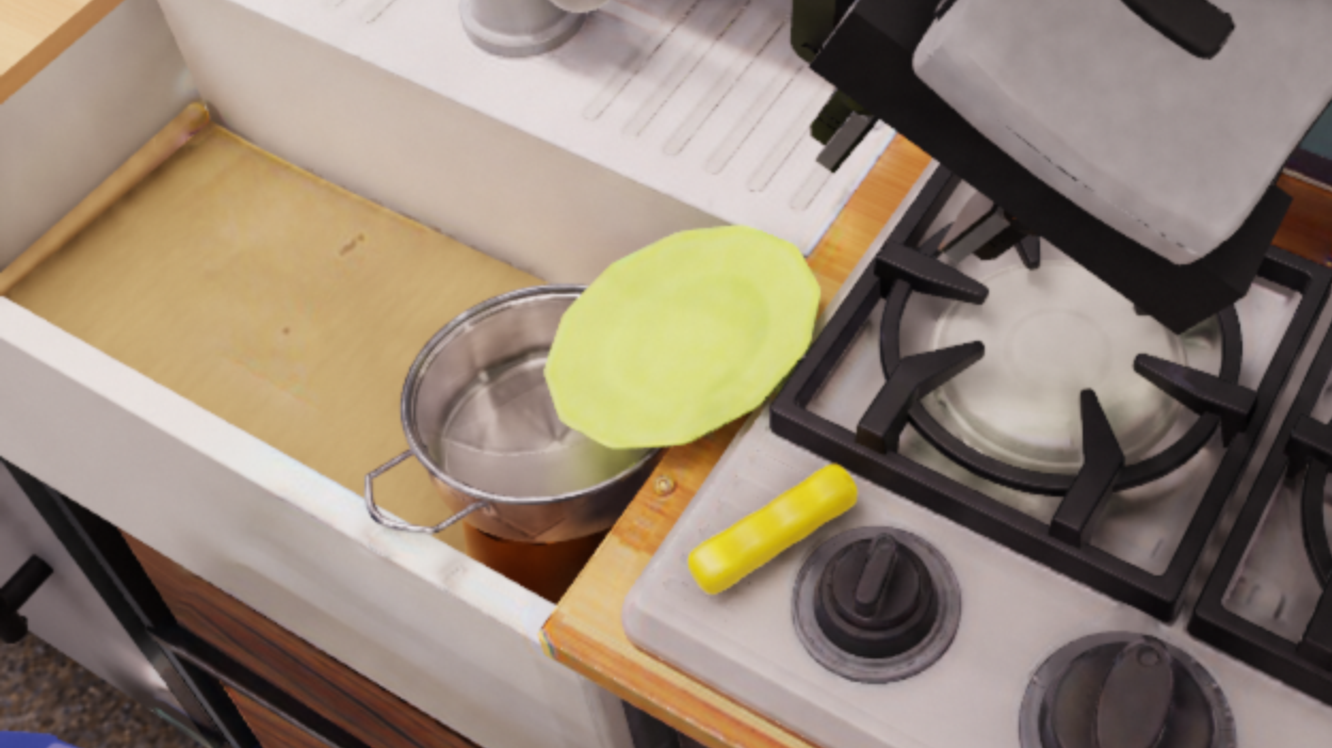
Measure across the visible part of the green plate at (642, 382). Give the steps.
Actual span ≈ 9.5 cm
Edges: (554, 401), (811, 272)
Apparent span = √((811 - 554)² + (401 - 272)²) = 288 px
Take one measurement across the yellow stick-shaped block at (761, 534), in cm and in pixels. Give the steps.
Actual span ≈ 5.5 cm
Edges: (694, 578), (850, 477)
Apparent span = √((850 - 694)² + (578 - 477)²) = 186 px
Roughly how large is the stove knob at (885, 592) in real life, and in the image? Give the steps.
Actual span ≈ 3.5 cm
Edges: (825, 633), (924, 566)
Apparent span = √((924 - 825)² + (633 - 566)²) = 120 px
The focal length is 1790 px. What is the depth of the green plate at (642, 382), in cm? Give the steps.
Depth = focal length × actual span / apparent span = 1790 × 9.5 / 288 = 59.0 cm
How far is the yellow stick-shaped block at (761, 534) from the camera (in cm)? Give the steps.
Depth = focal length × actual span / apparent span = 1790 × 5.5 / 186 = 52.9 cm
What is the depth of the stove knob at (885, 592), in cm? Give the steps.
Depth = focal length × actual span / apparent span = 1790 × 3.5 / 120 = 52.2 cm
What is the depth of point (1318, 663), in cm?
49.6
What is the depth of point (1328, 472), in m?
0.535
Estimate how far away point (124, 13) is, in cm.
74.2
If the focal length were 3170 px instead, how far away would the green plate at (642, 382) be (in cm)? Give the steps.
Depth = focal length × actual span / apparent span = 3170 × 9.5 / 288 = 104.6 cm
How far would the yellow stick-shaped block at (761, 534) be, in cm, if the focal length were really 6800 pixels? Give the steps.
Depth = focal length × actual span / apparent span = 6800 × 5.5 / 186 = 201.1 cm
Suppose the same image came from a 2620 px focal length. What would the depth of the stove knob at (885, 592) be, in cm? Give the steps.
Depth = focal length × actual span / apparent span = 2620 × 3.5 / 120 = 76.4 cm
